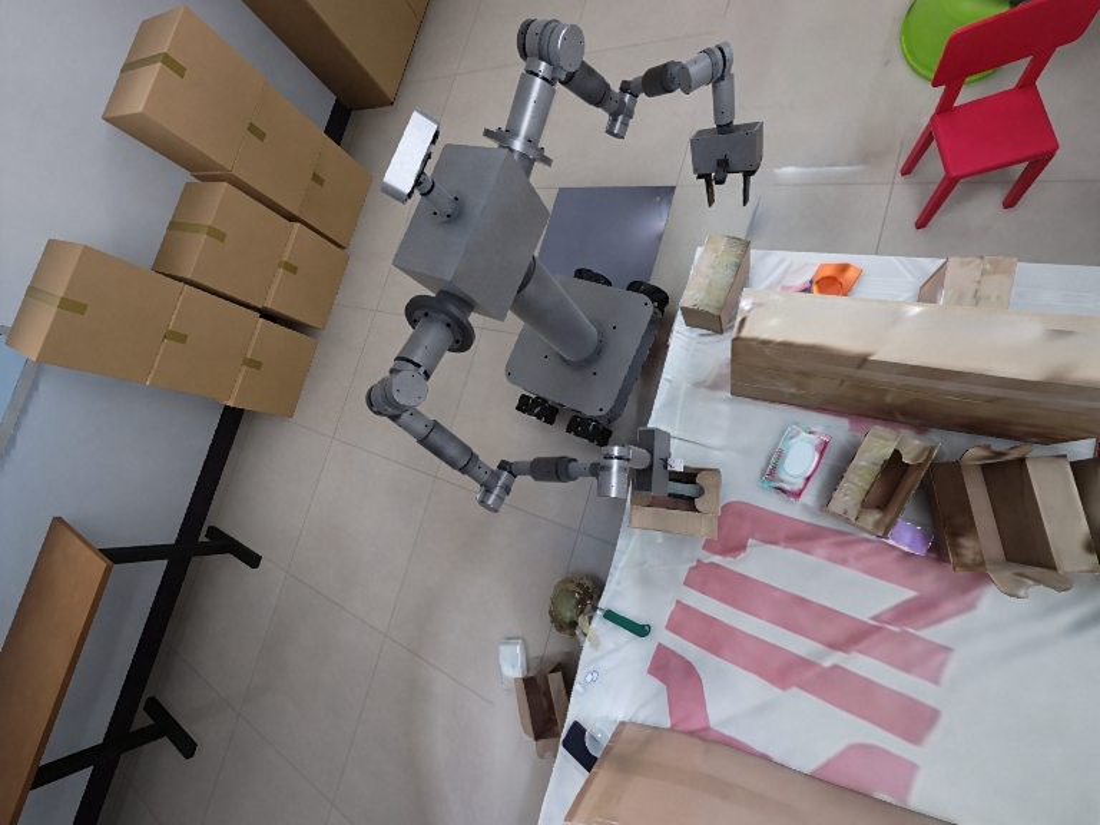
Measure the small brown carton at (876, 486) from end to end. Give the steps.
Real size ~ 21.9 cm
Edges: (854, 526), (905, 435)
Size in the image = sqrt((905 - 854)**2 + (526 - 435)**2) = 104 px
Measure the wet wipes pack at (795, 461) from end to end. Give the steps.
Real size ~ 16.5 cm
Edges: (780, 491), (811, 431)
Size in the image = sqrt((811 - 780)**2 + (491 - 431)**2) = 68 px
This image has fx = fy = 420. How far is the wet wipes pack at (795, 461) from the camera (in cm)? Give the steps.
Distance from the camera = focal length * real size / size in the image = 420 * 16.5 / 68 = 101.9 cm
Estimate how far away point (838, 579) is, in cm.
99.9
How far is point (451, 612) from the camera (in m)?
1.944
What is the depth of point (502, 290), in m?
0.986
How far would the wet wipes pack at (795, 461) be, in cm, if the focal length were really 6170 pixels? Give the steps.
Distance from the camera = focal length * real size / size in the image = 6170 * 16.5 / 68 = 1497.1 cm
